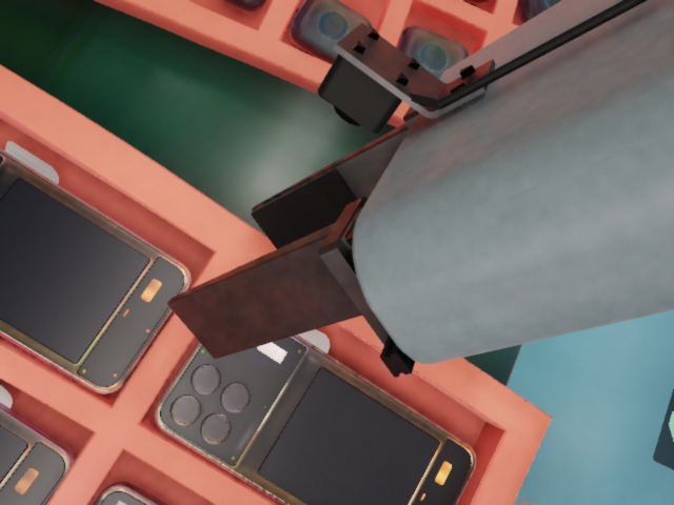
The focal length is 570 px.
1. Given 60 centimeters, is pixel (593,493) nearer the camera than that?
No
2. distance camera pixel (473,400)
Approx. 31.4 centimeters
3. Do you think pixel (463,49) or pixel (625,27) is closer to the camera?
Pixel (625,27)
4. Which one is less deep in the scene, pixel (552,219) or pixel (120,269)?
Pixel (552,219)
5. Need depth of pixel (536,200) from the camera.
Approx. 10.8 centimeters
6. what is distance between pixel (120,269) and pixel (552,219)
Approx. 24.4 centimeters
